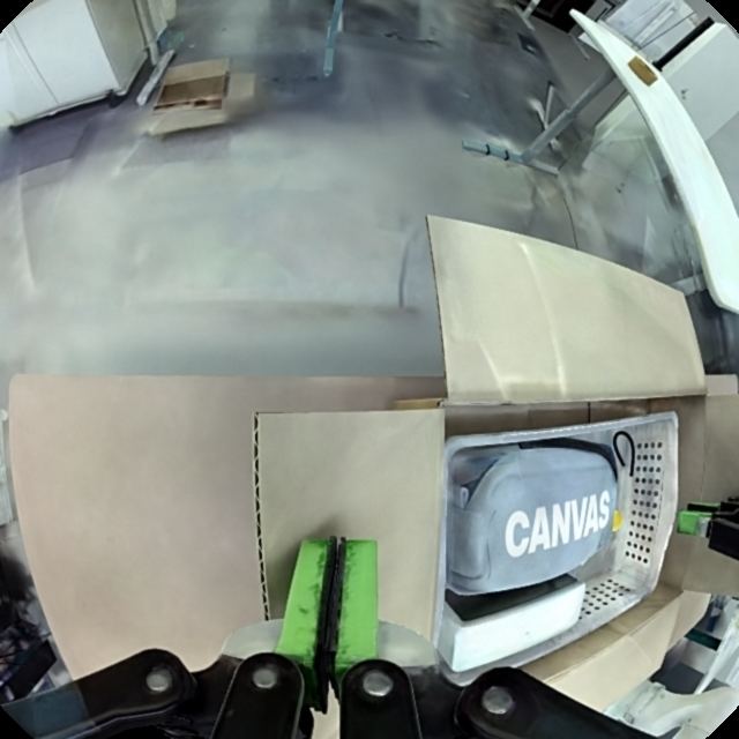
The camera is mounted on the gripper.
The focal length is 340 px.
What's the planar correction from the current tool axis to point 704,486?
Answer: 387 millimetres to the right, 109 millimetres down
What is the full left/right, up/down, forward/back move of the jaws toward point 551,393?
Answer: 120 millimetres to the right, 16 millimetres up, 115 millimetres forward
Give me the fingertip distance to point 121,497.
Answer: approx. 243 millimetres
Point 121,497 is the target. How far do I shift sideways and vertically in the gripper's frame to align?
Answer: 196 millimetres to the left, 77 millimetres down
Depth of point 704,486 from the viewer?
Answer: approx. 240 millimetres
